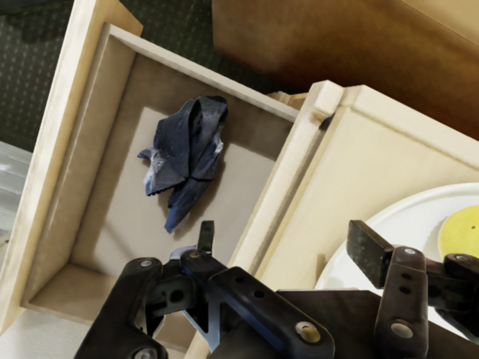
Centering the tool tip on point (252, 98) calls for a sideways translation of 3 mm to the left.
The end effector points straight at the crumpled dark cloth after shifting 90 mm to the left and 17 mm up.
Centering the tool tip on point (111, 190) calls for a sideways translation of 192 mm to the left.
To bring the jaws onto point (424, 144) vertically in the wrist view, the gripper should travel 43 mm up.
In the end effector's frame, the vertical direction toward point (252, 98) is up.
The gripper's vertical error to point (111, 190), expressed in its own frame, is 41 mm down.
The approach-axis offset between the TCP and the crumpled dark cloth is 179 mm.
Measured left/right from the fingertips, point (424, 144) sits 129 mm to the right.
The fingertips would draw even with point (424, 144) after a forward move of 61 mm.
